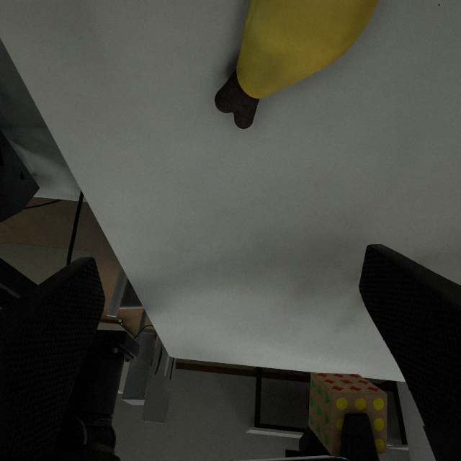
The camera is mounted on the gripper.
### Before approaching the yellow plush banana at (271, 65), how far must I move horizontally and vertically to be lined up in meters? Count left and up as positive.
[-0.019, 0.068]

### the move, not forward, that aims the claw at the patterned cube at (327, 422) in meters? Count left and up as positive.
[-0.095, -0.236]

### How far is the point at (323, 28) from the end of the gripper fingers in meters?
0.094

### For the fingers to point straight at the point at (427, 127), how much horizontal and vertical travel is needed in meters? Positive means left and up.
[-0.123, 0.033]

### How far does the camera sit from the patterned cube in meters?
0.310

### Tell the distance of the fingers tips to the point at (233, 216). [meters]
0.169

